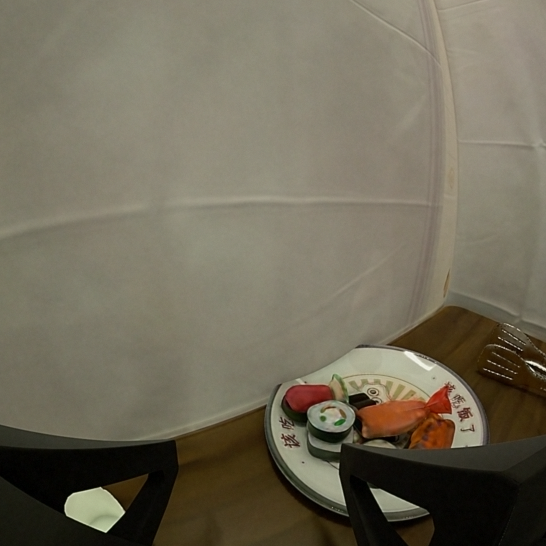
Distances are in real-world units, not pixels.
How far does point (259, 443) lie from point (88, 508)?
0.142m

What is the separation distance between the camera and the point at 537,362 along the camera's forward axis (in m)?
0.205

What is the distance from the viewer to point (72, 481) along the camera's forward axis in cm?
3.0

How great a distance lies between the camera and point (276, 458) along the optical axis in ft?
0.495

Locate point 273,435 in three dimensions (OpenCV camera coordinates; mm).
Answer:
(0, 118, 171)

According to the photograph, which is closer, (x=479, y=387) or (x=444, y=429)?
(x=444, y=429)

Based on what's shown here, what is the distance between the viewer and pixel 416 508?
0.333 feet

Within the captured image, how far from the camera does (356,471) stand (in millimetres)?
63

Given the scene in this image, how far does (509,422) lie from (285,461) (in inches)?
8.55

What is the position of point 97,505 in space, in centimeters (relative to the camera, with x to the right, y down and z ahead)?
(-11.2, 14.8, 10.0)

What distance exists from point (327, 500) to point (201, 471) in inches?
3.74

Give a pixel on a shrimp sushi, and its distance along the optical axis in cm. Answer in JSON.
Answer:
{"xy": [387, 426], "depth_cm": 15.8}

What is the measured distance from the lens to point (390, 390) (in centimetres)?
22.1

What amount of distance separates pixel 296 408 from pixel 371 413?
57 millimetres

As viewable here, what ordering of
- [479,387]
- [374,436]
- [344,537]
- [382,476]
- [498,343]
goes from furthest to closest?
[498,343] > [479,387] > [374,436] > [344,537] > [382,476]

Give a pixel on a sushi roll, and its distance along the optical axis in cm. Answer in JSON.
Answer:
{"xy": [339, 418], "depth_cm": 16.6}

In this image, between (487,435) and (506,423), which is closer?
(487,435)

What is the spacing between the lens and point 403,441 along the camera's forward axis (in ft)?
0.537

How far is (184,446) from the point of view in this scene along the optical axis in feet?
0.588
